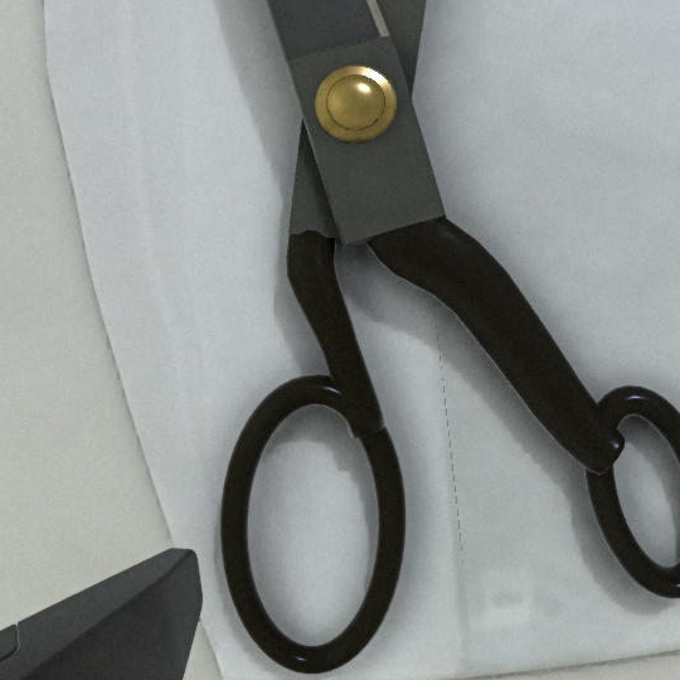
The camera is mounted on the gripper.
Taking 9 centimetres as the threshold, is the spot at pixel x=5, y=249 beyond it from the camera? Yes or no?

yes

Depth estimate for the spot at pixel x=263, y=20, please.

approx. 17.3 centimetres

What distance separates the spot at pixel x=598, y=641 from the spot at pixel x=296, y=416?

approx. 10.6 centimetres

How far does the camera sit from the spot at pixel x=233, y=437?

approx. 18.8 centimetres

